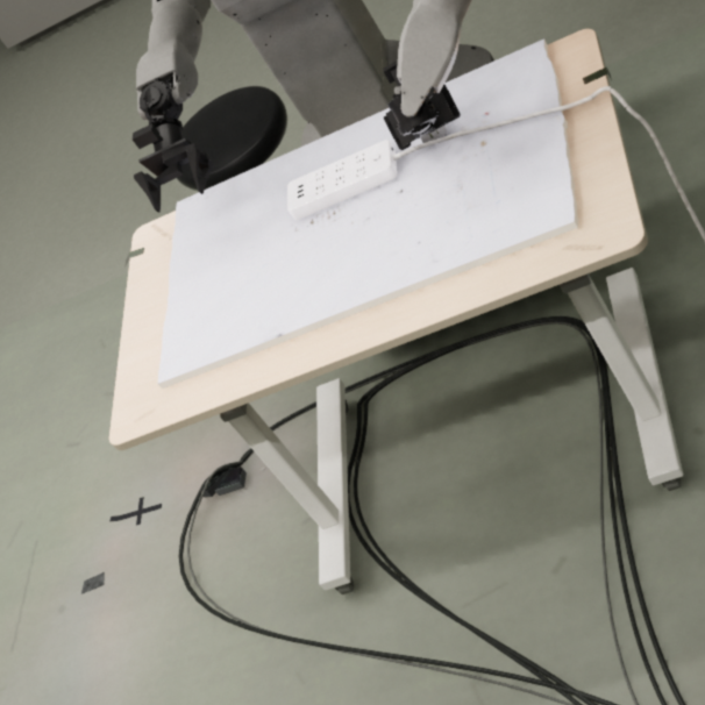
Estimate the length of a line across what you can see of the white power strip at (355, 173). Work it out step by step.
Real span ≈ 22.7 cm
Opposite edges: (287, 203), (399, 154)
Apparent span = √((399 - 287)² + (203 - 154)²) = 122 px
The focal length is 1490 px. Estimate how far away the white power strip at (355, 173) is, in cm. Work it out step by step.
Distance = focal length × real span / apparent span = 1490 × 22.7 / 122 = 277.2 cm
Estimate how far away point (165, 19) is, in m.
2.956
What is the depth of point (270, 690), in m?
2.983
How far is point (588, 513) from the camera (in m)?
2.852
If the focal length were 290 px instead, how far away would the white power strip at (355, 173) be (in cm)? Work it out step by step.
Distance = focal length × real span / apparent span = 290 × 22.7 / 122 = 54.0 cm
